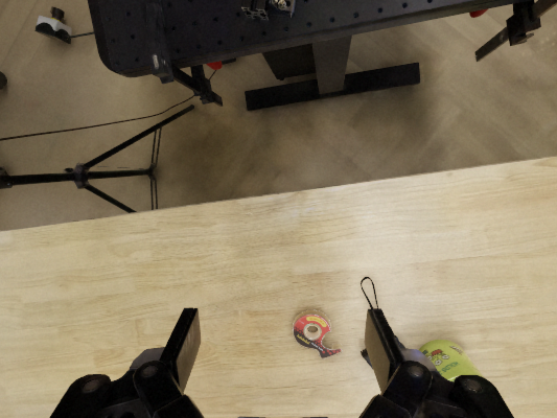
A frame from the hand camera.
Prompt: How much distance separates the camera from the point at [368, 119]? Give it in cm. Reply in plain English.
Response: In camera coordinates, the point at [368, 119] has a depth of 114.4 centimetres.

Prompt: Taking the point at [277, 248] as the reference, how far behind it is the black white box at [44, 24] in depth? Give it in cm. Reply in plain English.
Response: The camera's distance to the black white box at [44, 24] is greater than its distance to the point at [277, 248] by 62.4 centimetres.

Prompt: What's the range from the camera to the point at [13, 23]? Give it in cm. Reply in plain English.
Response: The point at [13, 23] is at a depth of 126.6 centimetres.

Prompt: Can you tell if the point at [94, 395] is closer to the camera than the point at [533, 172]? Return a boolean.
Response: True

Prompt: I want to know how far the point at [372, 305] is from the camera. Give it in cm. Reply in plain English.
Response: The depth of the point at [372, 305] is 53.8 centimetres.

